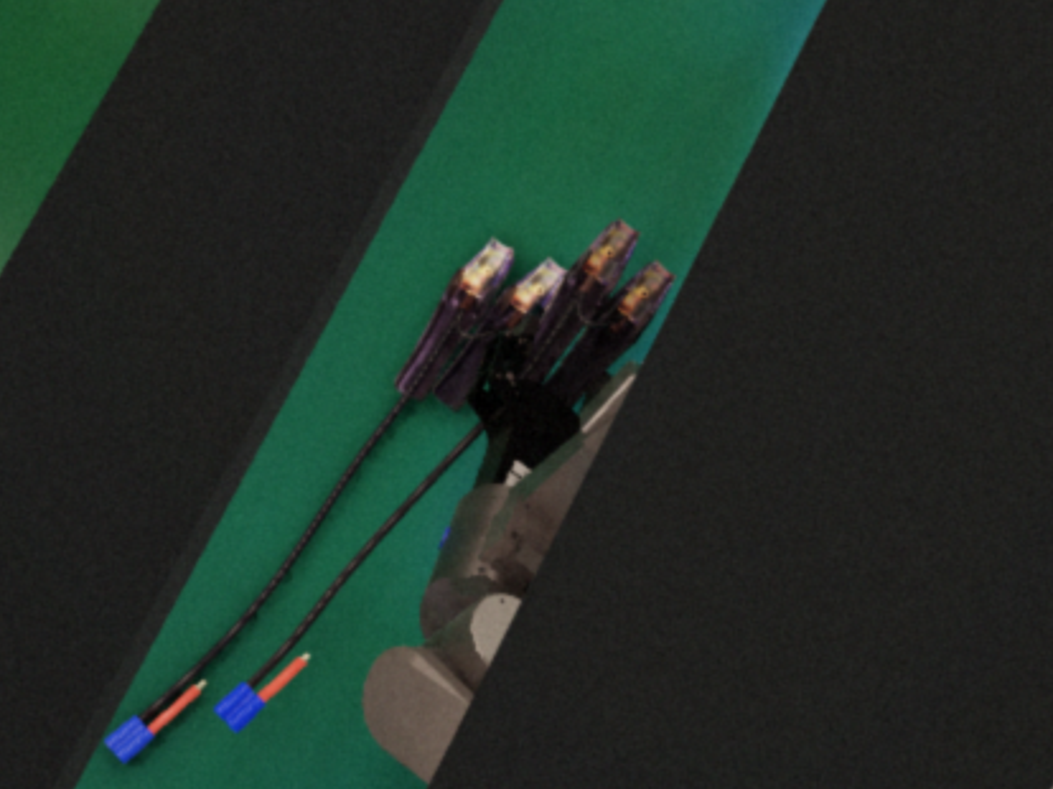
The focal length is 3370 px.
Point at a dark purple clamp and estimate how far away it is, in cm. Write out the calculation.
Location: (558, 327)
Endpoints: (557, 289), (633, 343)
Size in pixels = √((633 - 557)² + (343 - 289)²) = 93 px
Physical size ≈ 5.6 cm
Depth = focal length · physical size / size in pixels = 3370 · 5.6 / 93 = 202.9 cm
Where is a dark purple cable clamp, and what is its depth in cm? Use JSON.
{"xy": [461, 316], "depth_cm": 216.3}
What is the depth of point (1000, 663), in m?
0.727
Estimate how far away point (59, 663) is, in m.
0.755
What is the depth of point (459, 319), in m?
2.161
